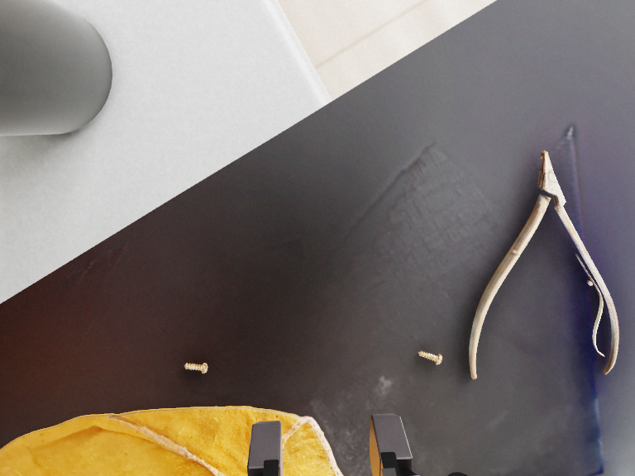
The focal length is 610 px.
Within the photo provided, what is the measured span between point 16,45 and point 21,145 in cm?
24.8

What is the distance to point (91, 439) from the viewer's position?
0.768ft

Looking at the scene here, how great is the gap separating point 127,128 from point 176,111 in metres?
0.05

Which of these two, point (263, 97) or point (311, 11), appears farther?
point (311, 11)

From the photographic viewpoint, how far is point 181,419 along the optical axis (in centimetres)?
23.3

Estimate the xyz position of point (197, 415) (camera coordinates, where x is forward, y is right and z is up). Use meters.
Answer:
(0.233, -0.046, -0.068)

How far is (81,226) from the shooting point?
651 mm

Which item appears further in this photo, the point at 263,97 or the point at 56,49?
the point at 263,97

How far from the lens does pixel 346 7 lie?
0.88m

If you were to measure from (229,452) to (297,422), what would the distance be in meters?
0.03

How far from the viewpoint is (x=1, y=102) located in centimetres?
41.7

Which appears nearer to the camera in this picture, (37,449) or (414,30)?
(37,449)

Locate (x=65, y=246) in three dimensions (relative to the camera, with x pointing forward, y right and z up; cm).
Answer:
(65.4, -27.2, -0.9)

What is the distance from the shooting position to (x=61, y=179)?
64.1 cm

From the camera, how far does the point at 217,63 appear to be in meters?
0.62

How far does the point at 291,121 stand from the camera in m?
0.64

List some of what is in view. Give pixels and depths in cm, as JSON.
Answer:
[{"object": "metal nippers", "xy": [521, 245], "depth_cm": 22.1}]

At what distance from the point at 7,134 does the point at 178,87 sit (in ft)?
0.60
